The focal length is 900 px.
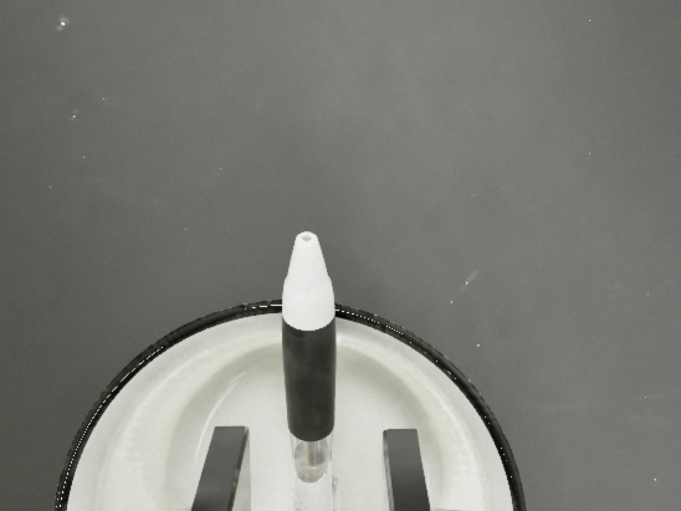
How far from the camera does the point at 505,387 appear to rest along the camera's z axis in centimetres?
26.9

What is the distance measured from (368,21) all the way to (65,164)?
103 millimetres

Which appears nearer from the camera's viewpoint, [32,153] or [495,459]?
[495,459]

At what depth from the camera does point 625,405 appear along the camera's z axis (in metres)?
0.268

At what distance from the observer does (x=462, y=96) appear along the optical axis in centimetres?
27.6

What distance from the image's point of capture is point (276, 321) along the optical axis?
188mm

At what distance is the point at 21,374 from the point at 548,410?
0.158 meters

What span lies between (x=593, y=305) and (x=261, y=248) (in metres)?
0.102

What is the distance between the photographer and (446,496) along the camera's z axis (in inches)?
9.63

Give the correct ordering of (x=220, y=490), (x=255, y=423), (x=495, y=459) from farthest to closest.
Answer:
(x=255, y=423) → (x=495, y=459) → (x=220, y=490)

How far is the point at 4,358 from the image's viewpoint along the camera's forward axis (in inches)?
10.62

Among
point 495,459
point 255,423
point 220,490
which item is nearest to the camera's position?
point 220,490

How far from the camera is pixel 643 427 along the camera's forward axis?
26.8cm

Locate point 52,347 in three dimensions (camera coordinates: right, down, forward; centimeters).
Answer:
(-8.6, 2.8, 27.0)

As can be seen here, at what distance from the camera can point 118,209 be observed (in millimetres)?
274

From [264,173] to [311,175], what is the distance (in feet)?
0.047

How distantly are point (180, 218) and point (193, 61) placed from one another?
49mm

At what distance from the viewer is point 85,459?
0.184 metres

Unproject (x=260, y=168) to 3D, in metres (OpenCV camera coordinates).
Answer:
(-0.024, -0.026, 0.275)

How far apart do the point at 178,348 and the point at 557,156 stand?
0.468 ft

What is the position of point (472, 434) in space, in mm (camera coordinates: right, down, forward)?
(28, 38, 188)

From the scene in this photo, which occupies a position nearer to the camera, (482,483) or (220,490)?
(220,490)
